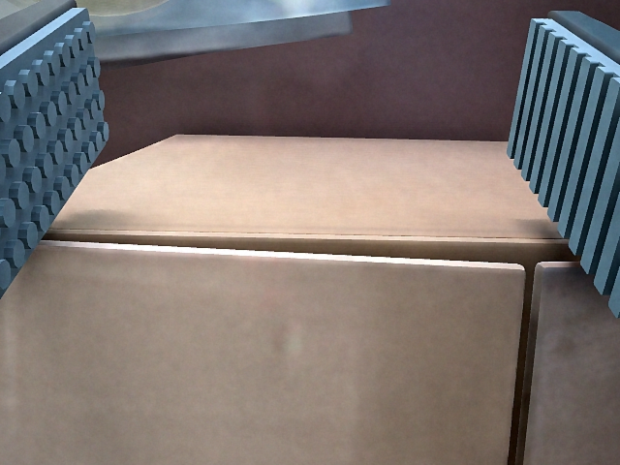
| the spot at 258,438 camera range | 9.5 cm |
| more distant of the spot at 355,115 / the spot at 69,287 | the spot at 355,115 |
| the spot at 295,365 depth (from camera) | 9.2 cm |
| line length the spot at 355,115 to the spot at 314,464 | 21.4 cm |
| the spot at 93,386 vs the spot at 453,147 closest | the spot at 93,386 |
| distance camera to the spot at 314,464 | 9.5 cm |
